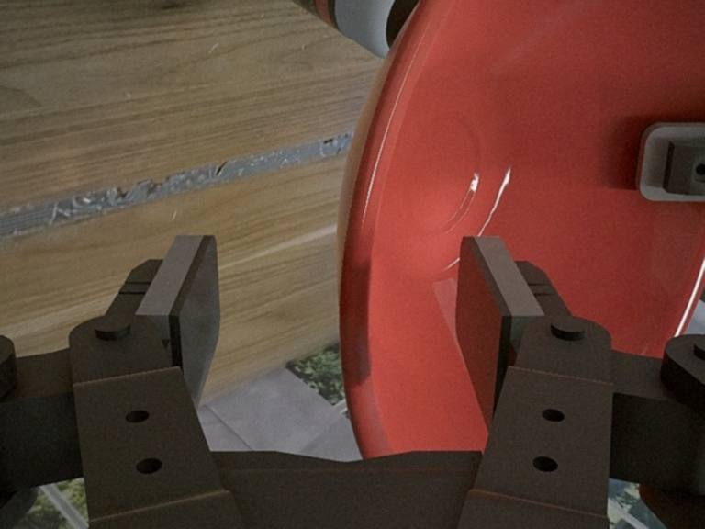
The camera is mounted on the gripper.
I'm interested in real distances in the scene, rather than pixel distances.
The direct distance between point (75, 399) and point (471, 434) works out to 142 mm.
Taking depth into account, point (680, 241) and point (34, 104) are 377 mm apart.
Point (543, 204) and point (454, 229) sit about 33 mm from each other.
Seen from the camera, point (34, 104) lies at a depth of 478 mm.
